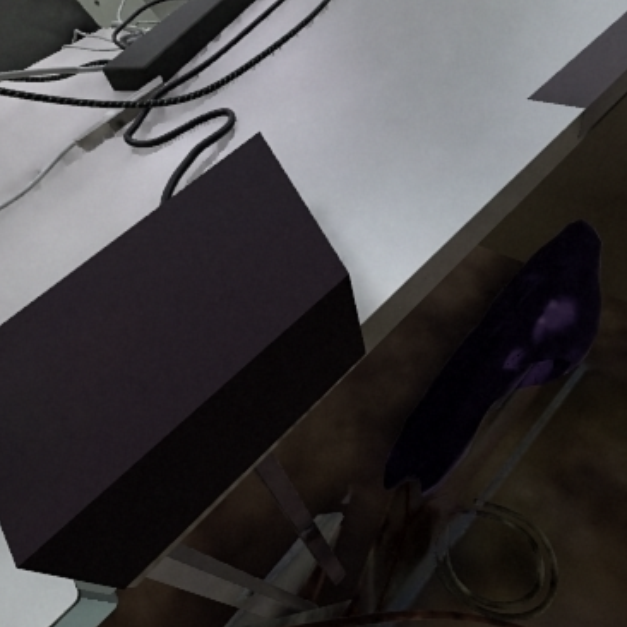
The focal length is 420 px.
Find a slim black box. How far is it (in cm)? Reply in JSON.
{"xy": [175, 48], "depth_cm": 45.9}
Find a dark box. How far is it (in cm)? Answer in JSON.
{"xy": [101, 425], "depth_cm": 12.9}
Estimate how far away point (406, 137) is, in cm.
27.3
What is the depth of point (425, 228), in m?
0.217
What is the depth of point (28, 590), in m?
0.155
